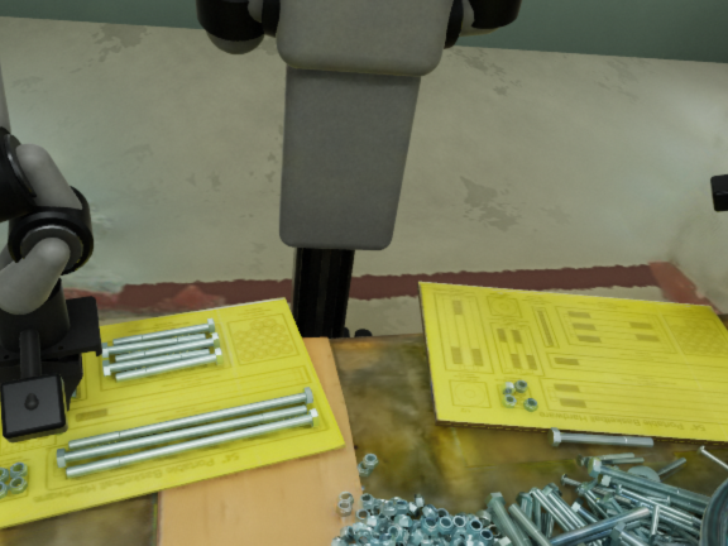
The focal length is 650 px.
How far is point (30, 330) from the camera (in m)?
0.505
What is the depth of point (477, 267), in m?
2.098
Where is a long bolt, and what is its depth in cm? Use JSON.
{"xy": [163, 439], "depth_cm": 58.9}
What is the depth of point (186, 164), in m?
2.439
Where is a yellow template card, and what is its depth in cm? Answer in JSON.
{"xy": [640, 389], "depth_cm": 70.6}
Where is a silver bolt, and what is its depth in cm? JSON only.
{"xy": [527, 526], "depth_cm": 54.2}
